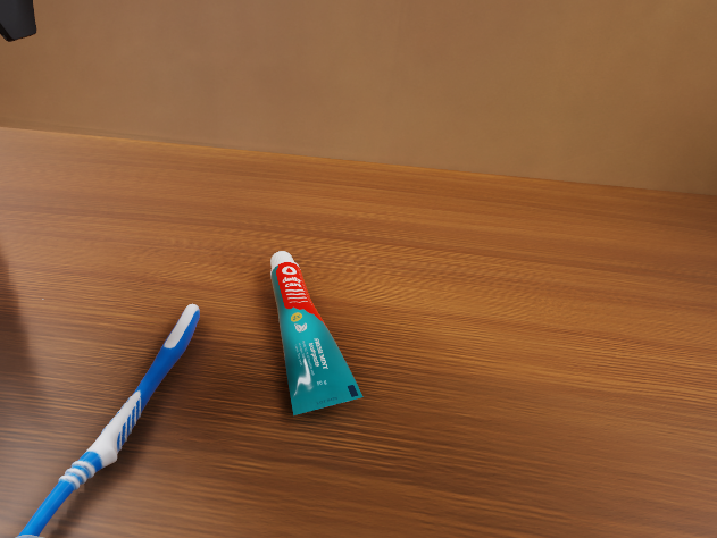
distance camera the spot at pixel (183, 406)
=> The camera is 23.0 centimetres from the spot at pixel (183, 406).
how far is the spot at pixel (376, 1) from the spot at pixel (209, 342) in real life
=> ~42.7 centimetres
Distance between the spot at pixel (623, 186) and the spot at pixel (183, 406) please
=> Around 57.6 centimetres, point to point.
